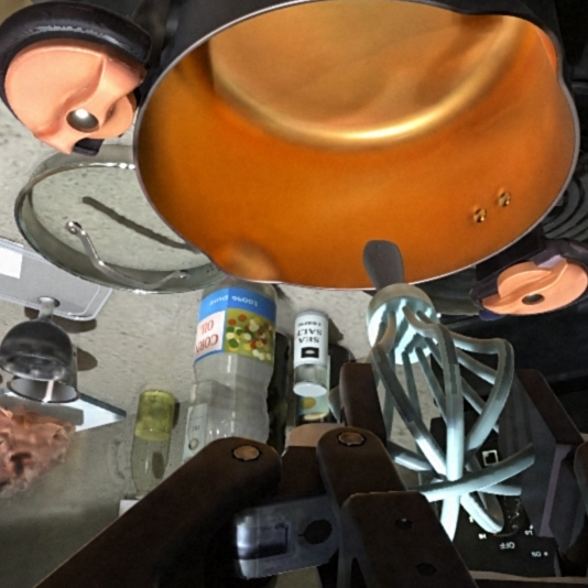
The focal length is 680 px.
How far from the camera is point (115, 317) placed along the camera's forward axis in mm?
914

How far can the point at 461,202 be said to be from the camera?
17.58 inches

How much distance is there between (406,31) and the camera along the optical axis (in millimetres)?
428

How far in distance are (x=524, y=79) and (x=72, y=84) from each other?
0.272 metres

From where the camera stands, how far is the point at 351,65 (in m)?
0.453

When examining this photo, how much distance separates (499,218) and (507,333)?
357 mm

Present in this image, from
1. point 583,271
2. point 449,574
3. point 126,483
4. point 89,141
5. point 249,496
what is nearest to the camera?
point 449,574

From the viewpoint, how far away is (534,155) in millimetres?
394

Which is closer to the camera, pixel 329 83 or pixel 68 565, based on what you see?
pixel 68 565

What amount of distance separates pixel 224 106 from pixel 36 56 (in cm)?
21.9

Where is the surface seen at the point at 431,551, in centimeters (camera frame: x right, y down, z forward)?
(1.7, 3.2, 8.4)

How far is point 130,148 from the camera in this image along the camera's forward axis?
24.10 inches

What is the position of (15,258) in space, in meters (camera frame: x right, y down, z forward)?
(-0.320, -0.041, 0.784)

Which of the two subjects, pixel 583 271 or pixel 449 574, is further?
pixel 583 271

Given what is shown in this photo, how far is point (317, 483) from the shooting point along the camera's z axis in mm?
115

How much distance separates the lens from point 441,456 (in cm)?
13.8

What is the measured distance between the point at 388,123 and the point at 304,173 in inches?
2.76
